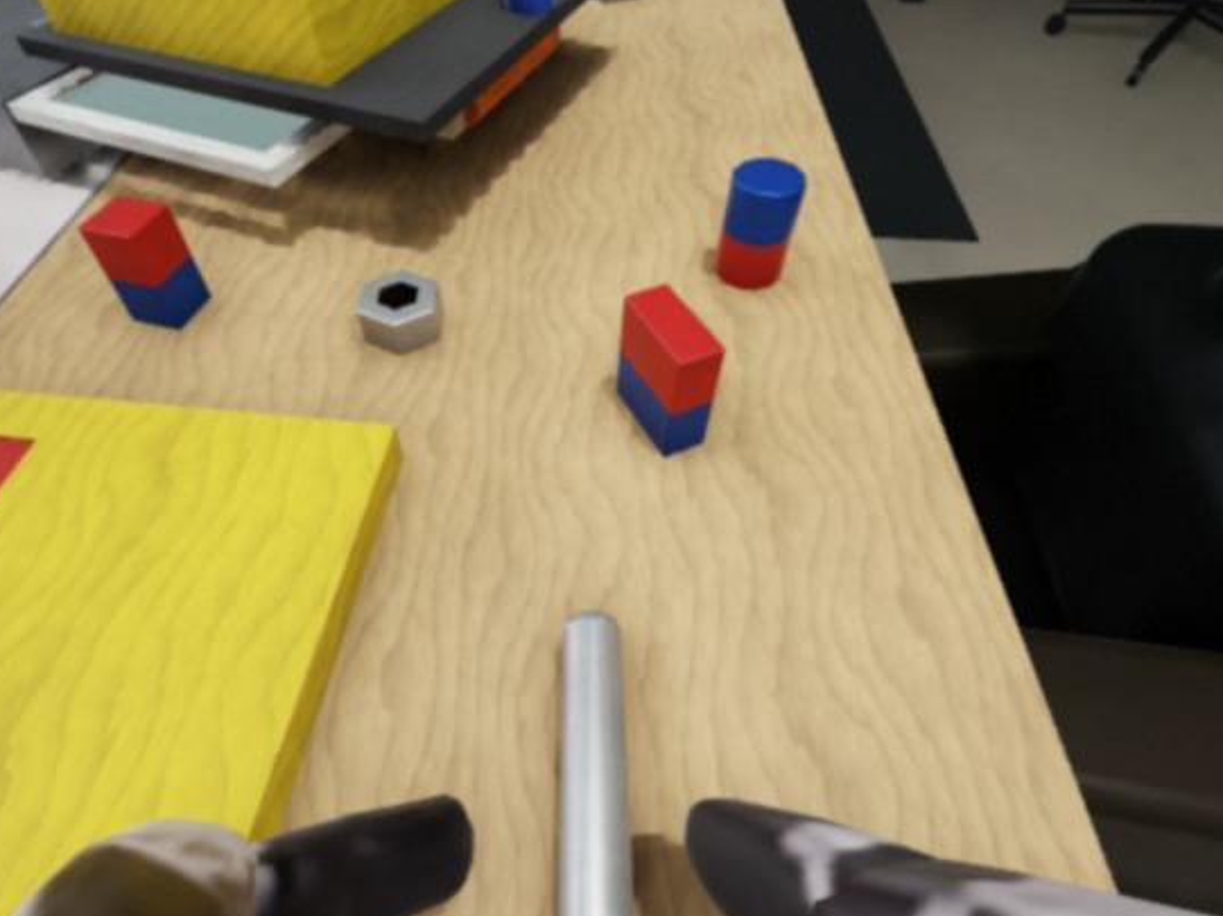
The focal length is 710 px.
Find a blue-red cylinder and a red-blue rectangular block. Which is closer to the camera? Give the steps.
Blue-red cylinder: at (751, 209), depth ≈ 19.4 cm
Red-blue rectangular block: at (668, 358), depth ≈ 15.3 cm
Compare the depths: 15.3 < 19.4
Answer: red-blue rectangular block
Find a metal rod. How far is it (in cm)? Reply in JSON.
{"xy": [602, 899], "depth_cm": 10.6}
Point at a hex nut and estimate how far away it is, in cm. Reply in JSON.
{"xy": [403, 322], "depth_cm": 19.1}
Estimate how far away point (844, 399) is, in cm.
18.5
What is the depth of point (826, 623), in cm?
14.6
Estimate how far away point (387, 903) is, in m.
0.077
